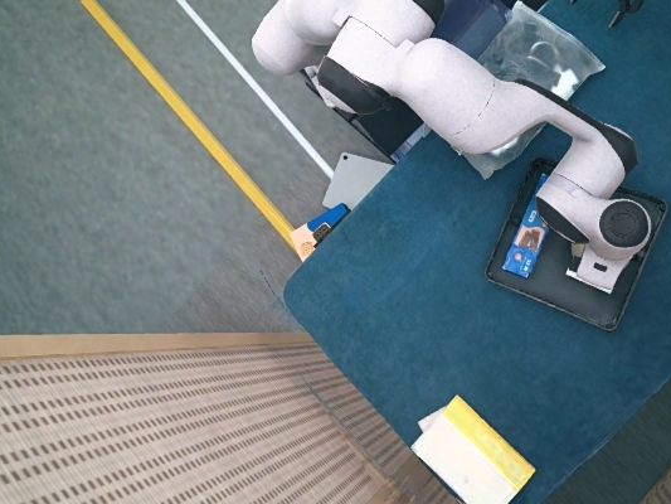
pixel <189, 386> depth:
1.22 m
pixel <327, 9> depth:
1.01 m
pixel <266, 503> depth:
1.10 m
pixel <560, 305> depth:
1.44 m
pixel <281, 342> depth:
1.83 m
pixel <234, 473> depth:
1.10 m
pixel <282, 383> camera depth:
1.60 m
